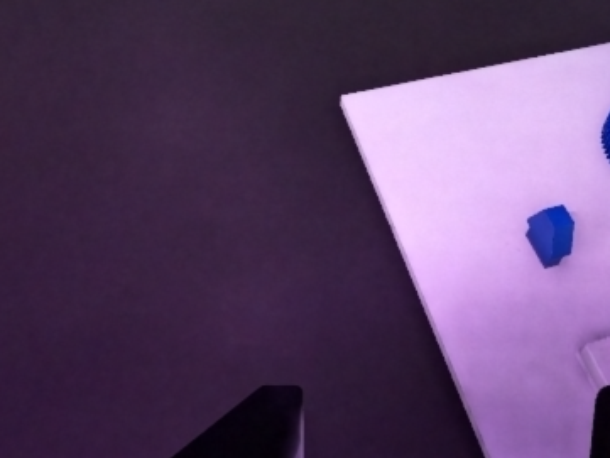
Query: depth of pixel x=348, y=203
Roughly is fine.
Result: 33 cm
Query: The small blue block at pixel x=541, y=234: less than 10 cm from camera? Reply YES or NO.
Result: NO
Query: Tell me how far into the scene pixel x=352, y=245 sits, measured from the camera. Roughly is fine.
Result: 32 cm
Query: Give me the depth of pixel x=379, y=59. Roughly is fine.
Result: 39 cm
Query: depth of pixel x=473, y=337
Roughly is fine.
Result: 29 cm
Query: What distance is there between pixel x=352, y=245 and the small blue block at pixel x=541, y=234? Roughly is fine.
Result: 8 cm
